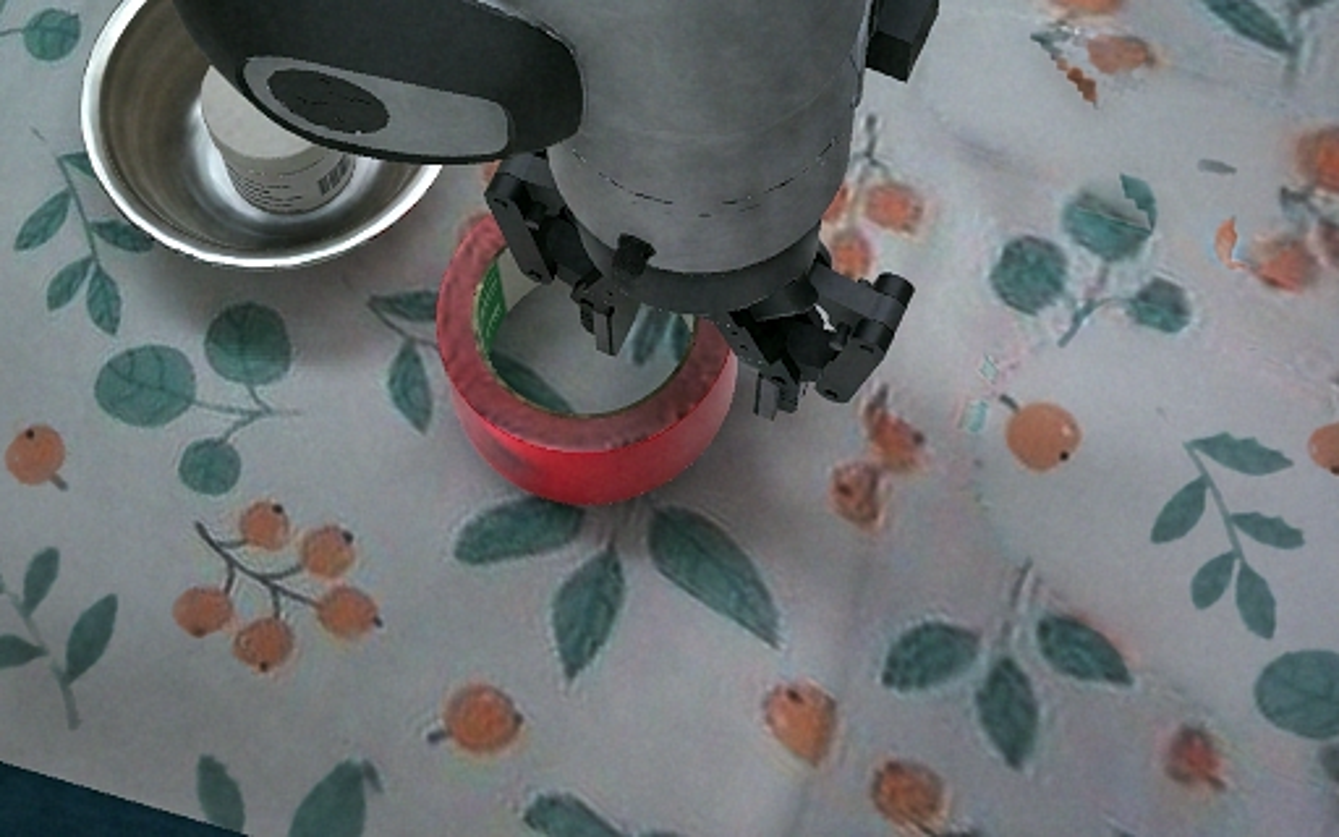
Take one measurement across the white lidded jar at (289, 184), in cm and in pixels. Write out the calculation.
True size: about 4.1 cm
Edges: (235, 188), (350, 180)
Apparent size = sqrt((350 - 235)^2 + (188 - 180)^2) = 115 px
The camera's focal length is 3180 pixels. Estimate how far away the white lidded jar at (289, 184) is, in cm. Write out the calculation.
Distance from the camera = focal length * true size / apparent size = 3180 * 4.1 / 115 = 113.4 cm
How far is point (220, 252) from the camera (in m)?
1.096
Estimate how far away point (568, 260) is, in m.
1.031
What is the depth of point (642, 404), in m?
1.070
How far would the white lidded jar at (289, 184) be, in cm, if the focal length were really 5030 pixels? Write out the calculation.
Distance from the camera = focal length * true size / apparent size = 5030 * 4.1 / 115 = 179.3 cm
